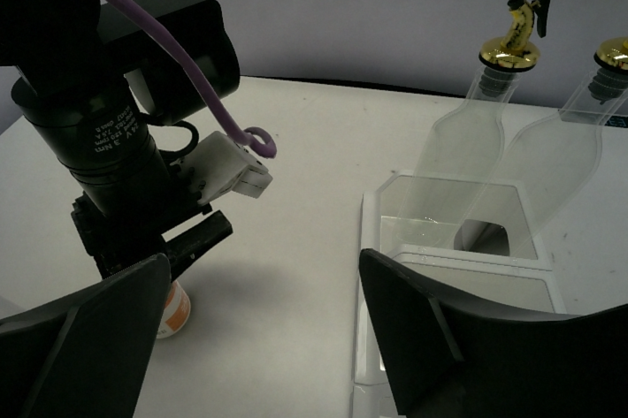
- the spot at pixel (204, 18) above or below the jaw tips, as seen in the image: above
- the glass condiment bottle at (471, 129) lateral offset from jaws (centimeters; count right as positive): 16.0
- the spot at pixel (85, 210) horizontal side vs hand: left
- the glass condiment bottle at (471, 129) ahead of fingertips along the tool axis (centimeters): 13.3
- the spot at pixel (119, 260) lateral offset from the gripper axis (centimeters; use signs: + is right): -10.9
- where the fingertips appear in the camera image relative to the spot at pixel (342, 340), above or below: above
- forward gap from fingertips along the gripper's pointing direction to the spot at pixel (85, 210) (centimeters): 10.0
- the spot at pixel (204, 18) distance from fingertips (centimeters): 15.0
